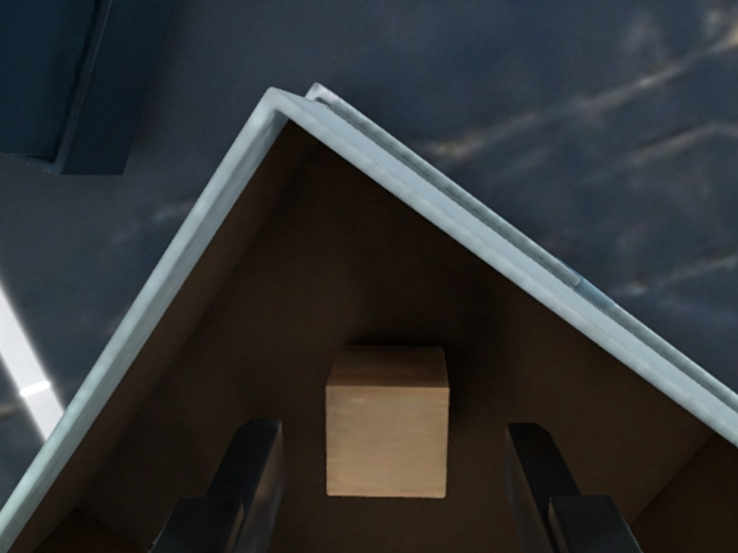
How much is the distance from the light blue box @ (365, 124) to the dark blue container @ (87, 138)?
[A] 41mm
[B] 64mm
[B]
how far away is the dark blue container @ (87, 138) from the camera in this shot
[A] 139mm
[B] 39mm
[C] 74mm
[A]
Tell me the distance from the camera to pixel (86, 182).
[A] 99mm
[B] 299mm
[C] 172mm
[C]
whats closer to the camera the light blue box @ (365, 124) or pixel (647, 248)
[A] the light blue box @ (365, 124)
[B] pixel (647, 248)
[A]
From where this photo was taken, how far away is the small wooden cube @ (365, 455)?
[A] 33mm
[B] 143mm
[C] 69mm
[B]
What is the distance between the small wooden cube @ (365, 455) and pixel (115, 325), measured point to point?
[A] 49mm
[B] 27mm
[C] 88mm
[C]
how far away is pixel (115, 325) from the camera in this shot
[A] 314mm
[B] 181mm
[B]
